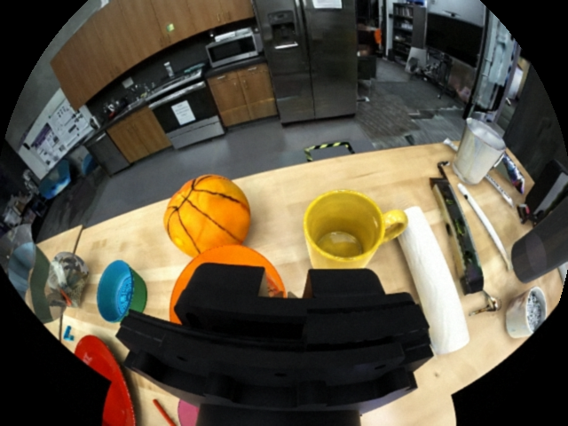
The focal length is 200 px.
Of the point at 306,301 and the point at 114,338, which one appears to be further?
the point at 114,338

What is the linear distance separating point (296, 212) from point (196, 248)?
0.17 metres

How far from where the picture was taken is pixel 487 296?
0.575ft

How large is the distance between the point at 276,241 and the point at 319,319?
0.906 feet

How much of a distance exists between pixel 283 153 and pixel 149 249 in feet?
5.77

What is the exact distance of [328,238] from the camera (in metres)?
0.29

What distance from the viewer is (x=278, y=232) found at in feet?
1.05

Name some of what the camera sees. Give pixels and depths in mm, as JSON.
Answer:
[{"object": "green bowl", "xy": [138, 295], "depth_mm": 255}, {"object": "small black spirit level", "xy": [471, 268], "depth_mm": 199}, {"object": "blue bowl", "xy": [110, 303], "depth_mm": 261}, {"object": "whitish grey cup", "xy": [477, 147], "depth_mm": 229}, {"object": "orange pumpkin", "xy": [220, 202], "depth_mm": 250}, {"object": "yellow mug", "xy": [343, 232], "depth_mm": 290}]

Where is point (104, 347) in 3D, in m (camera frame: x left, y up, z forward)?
(0.346, -0.259, 0.206)

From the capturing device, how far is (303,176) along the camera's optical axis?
1.248ft

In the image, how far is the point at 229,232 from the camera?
0.26m

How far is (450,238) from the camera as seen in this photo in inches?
9.75

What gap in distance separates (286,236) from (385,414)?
0.31 meters

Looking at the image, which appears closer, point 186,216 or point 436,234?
point 186,216

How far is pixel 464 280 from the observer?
0.20 m

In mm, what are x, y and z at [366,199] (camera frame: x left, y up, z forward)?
(-93, 15, 209)

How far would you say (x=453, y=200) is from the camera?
271 mm

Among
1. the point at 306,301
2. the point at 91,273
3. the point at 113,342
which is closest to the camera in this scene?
the point at 306,301
